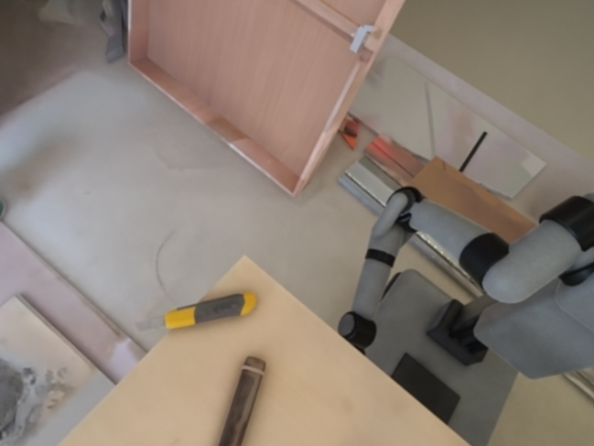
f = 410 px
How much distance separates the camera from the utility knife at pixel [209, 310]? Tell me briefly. About 0.6 metres from the camera.
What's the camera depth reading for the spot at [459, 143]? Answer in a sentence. I'd estimate 2.1 metres.
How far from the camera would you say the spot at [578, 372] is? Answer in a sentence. Its depth is about 1.6 metres.
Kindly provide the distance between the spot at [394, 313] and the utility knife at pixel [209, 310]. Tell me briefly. Best guess: 0.9 metres.
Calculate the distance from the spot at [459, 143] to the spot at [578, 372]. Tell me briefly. Around 1.1 metres.
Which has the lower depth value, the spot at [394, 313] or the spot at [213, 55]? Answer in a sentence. The spot at [394, 313] is the nearer one.
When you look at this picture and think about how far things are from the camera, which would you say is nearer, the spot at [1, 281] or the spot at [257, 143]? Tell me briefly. The spot at [1, 281].
